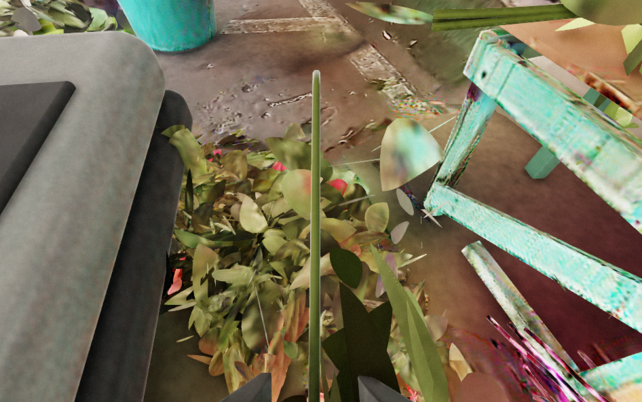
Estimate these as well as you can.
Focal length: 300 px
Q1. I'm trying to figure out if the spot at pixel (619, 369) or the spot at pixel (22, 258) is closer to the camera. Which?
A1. The spot at pixel (22, 258)

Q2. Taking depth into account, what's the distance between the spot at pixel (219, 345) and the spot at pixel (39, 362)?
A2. 0.16 m

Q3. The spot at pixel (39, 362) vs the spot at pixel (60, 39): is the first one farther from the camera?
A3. No

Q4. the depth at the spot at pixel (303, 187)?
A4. 0.34 m

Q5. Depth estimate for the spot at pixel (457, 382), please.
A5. 0.28 m

